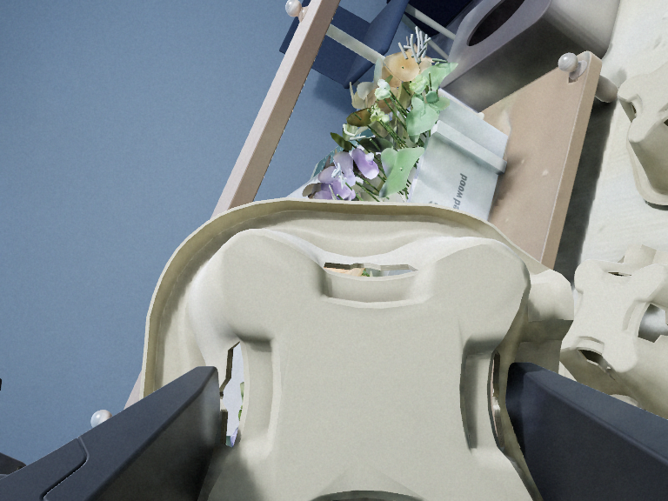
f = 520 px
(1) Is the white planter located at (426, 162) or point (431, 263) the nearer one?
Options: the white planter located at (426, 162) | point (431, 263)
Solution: point (431, 263)
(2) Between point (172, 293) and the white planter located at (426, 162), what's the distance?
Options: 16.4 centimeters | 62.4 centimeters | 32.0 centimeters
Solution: 32.0 centimeters
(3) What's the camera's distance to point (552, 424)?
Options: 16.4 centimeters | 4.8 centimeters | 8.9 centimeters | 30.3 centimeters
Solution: 8.9 centimeters
